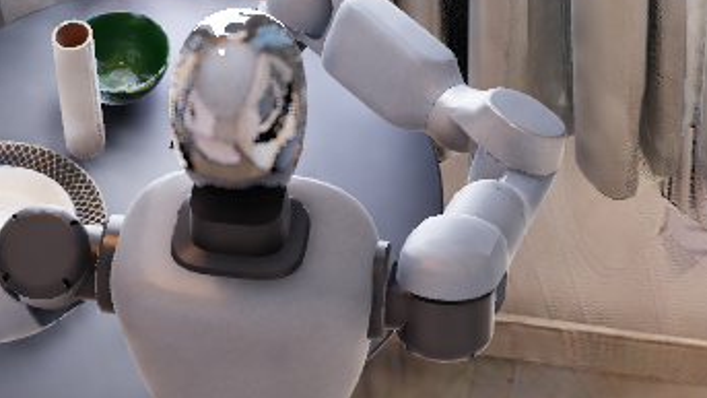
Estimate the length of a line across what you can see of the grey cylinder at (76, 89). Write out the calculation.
Physical size ~ 4.8 cm
Endpoints: (60, 91), (98, 87)
Apparent size = sqrt((98 - 60)**2 + (91 - 87)**2) = 38 px
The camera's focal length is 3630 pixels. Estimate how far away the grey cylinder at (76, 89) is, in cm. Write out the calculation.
Depth = focal length * physical size / apparent size = 3630 * 4.8 / 38 = 458.5 cm
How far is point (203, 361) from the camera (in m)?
3.713
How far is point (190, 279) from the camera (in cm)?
366.7
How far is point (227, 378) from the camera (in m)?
3.730
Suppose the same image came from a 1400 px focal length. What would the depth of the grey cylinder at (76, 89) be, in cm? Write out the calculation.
Depth = focal length * physical size / apparent size = 1400 * 4.8 / 38 = 176.8 cm
